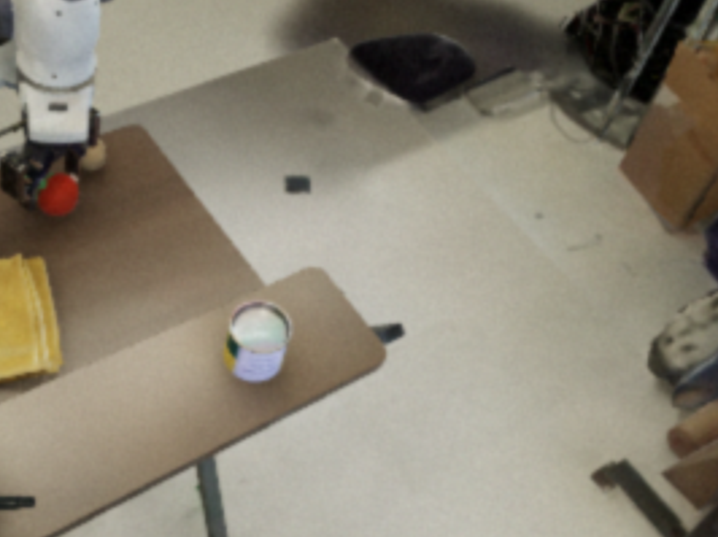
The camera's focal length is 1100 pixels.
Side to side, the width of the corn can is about sixty-one millimetres.
